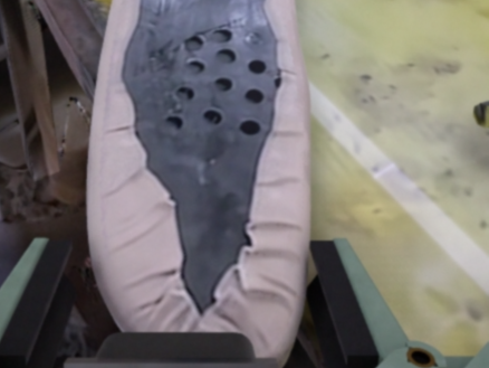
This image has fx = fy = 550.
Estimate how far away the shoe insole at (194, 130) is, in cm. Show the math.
Real size: about 8.3 cm
Edge pixels: (90, 130), (310, 130)
Size in the image = 310 - 90 = 220 px
Distance = focal length * real size / size in the image = 550 * 8.3 / 220 = 20.8 cm
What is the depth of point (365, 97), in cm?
24.9
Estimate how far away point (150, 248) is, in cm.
17.7
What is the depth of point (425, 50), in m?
0.27
